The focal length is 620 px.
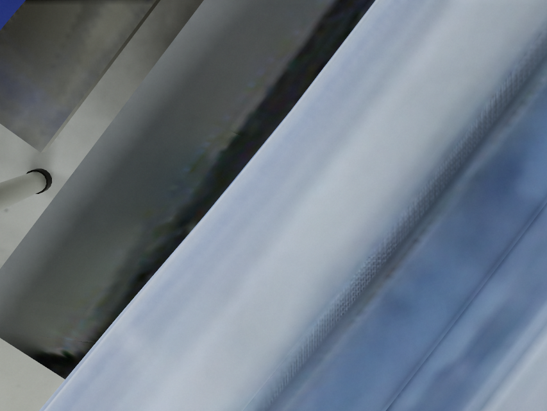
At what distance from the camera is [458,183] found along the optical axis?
120mm

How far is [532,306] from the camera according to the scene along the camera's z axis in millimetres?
113

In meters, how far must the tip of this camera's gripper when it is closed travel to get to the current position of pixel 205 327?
0.046

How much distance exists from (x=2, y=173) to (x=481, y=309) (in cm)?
102.3

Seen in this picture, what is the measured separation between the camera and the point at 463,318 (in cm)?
12.1

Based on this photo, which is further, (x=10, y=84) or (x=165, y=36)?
(x=165, y=36)

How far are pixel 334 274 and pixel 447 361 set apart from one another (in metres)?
0.029

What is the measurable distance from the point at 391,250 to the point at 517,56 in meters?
0.042

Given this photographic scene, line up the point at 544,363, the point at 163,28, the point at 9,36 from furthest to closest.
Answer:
the point at 163,28, the point at 9,36, the point at 544,363

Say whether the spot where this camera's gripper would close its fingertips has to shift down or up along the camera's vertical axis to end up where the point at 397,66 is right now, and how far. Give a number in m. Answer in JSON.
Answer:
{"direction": "up", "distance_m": 0.036}

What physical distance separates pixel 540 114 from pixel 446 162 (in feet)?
0.078

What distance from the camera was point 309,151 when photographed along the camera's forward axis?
0.112 meters

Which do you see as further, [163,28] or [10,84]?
[163,28]

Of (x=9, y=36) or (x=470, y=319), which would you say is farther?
(x=9, y=36)

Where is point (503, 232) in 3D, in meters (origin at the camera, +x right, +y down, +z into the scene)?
(0.045, 0.005, 0.122)

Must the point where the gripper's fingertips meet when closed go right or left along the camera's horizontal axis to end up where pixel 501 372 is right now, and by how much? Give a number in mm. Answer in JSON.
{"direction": "right", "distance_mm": 43}

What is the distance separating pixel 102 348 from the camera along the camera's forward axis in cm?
12.0

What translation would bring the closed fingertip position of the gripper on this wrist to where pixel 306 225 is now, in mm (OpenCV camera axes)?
(8, -8, 44)

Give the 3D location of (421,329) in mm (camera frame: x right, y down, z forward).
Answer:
(29, 24, 121)

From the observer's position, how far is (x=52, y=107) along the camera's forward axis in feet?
2.534

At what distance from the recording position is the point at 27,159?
1.018 metres

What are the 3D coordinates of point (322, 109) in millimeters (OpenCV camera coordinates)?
(9, -18, 113)

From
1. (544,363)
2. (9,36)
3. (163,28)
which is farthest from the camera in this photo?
(163,28)

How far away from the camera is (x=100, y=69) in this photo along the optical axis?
77.6 cm

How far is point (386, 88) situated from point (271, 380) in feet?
0.187

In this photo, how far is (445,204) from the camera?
0.120 meters

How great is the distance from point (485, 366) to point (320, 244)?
0.038 meters
